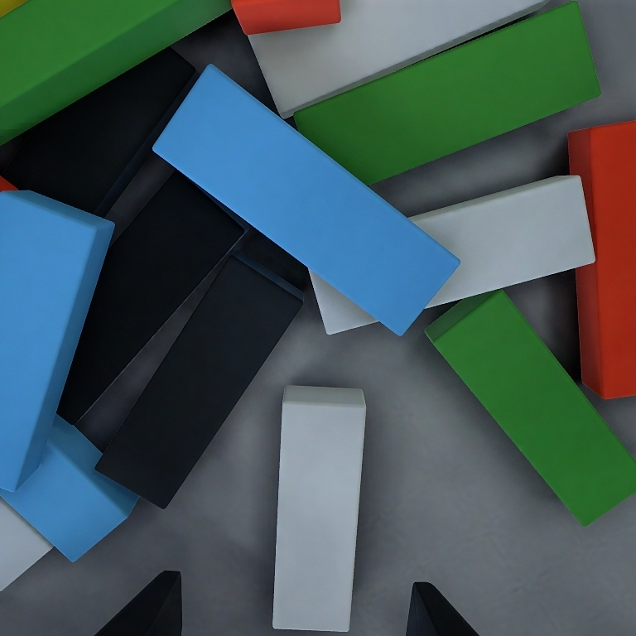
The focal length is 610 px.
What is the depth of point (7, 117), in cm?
9.4
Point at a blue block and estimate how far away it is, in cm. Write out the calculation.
Pixel: (210, 149)
Edges: (180, 105), (429, 302)
Apparent size = √((429 − 180)² + (302 − 105)²) = 318 px
Physical size ≈ 5.1 cm
Depth = focal length × physical size ÷ apparent size = 610 × 5.1 ÷ 318 = 9.8 cm
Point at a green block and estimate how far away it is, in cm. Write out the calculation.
Pixel: (386, 120)
Edges: (434, 56), (470, 146)
Apparent size = √((470 − 434)² + (146 − 56)²) = 97 px
Physical size ≈ 1.6 cm
Depth = focal length × physical size ÷ apparent size = 610 × 1.6 ÷ 97 = 10.1 cm
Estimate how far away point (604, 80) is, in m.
0.11
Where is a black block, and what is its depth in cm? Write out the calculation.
Pixel: (229, 341)
Edges: (131, 491), (271, 271)
Apparent size = √((271 − 131)² + (491 − 271)²) = 261 px
Physical size ≈ 5.2 cm
Depth = focal length × physical size ÷ apparent size = 610 × 5.2 ÷ 261 = 12.2 cm
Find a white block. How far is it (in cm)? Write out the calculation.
Pixel: (313, 446)
Edges: (313, 630), (325, 386)
Apparent size = √((325 − 313)² + (630 − 386)²) = 244 px
Physical size ≈ 5.2 cm
Depth = focal length × physical size ÷ apparent size = 610 × 5.2 ÷ 244 = 13.0 cm
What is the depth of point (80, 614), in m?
0.14
